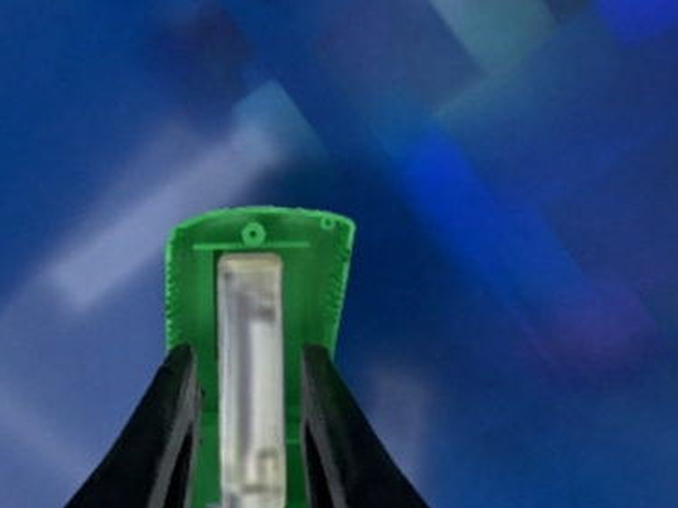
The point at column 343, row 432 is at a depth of 8cm.
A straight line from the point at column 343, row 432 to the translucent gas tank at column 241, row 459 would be 4cm long.
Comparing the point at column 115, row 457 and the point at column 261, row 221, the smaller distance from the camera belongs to the point at column 115, row 457.
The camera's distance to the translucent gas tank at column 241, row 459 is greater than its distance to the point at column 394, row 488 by 3cm.
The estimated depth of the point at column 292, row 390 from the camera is 11cm.
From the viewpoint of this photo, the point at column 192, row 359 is 9cm away.
